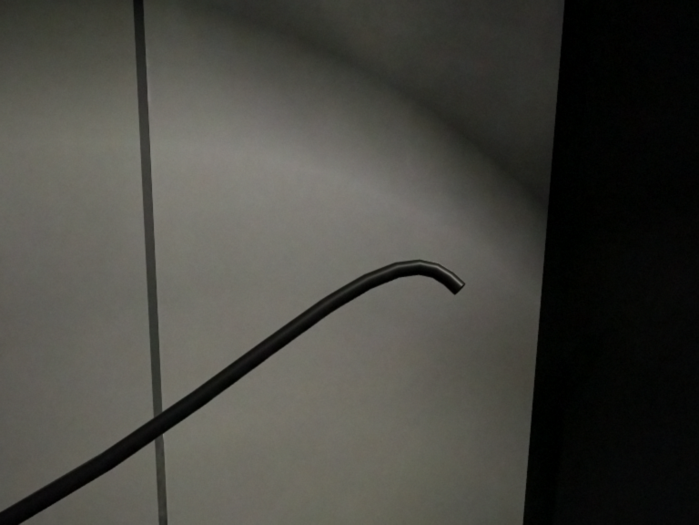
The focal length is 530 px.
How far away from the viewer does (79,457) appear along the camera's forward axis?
26.04 inches

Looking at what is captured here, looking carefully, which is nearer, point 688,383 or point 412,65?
point 412,65

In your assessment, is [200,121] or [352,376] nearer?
[200,121]

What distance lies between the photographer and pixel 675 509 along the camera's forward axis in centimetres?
130.0

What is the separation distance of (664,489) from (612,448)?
0.467 feet

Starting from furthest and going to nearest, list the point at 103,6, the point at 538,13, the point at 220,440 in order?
the point at 538,13
the point at 220,440
the point at 103,6

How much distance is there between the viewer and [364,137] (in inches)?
35.10

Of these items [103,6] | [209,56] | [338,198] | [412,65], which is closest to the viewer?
[103,6]

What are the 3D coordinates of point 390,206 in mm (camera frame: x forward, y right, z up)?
(954, 72, 100)

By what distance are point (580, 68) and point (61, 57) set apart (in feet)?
3.888

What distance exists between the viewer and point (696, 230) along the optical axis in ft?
3.961

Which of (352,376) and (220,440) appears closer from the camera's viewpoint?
(220,440)

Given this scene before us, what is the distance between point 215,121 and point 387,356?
1.739 ft

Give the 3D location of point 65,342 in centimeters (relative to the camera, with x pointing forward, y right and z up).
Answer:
(63.2, -33.5, -9.4)

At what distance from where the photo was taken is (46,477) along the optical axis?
0.640m

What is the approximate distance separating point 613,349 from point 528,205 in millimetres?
459

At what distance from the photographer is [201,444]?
772mm

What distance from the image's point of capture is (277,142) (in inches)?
30.81

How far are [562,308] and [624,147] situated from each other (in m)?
0.440

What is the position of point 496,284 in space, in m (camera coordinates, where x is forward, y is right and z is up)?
(1.213, 0.334, -0.051)

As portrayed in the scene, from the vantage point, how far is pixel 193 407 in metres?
0.133

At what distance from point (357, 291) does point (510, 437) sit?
4.410 ft

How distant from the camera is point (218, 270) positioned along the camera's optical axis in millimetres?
750
